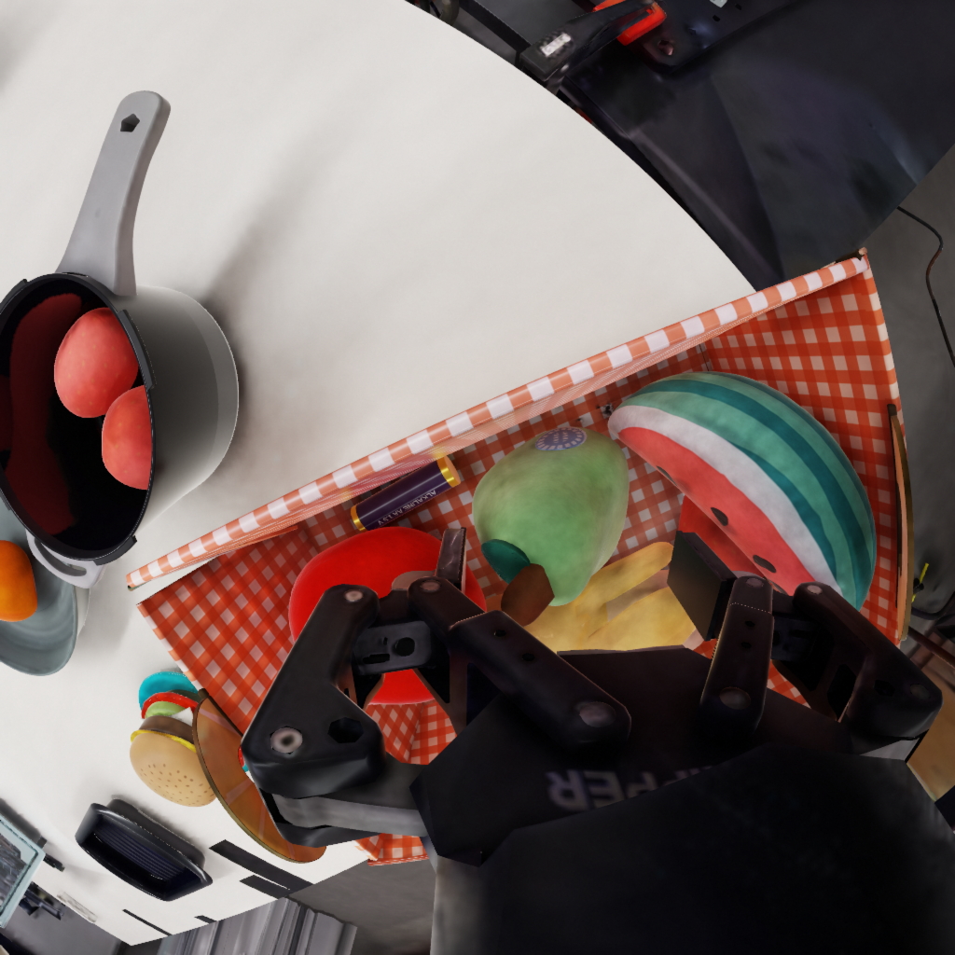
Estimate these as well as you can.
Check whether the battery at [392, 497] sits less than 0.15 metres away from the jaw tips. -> Yes
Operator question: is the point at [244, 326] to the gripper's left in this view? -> Yes
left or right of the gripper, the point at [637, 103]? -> Right, that's it.
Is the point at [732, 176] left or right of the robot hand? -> Confirmed: right.
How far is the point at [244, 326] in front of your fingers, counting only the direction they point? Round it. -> 6 centimetres in the pointing direction.
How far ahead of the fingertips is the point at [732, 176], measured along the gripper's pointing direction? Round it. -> 11 centimetres or so.
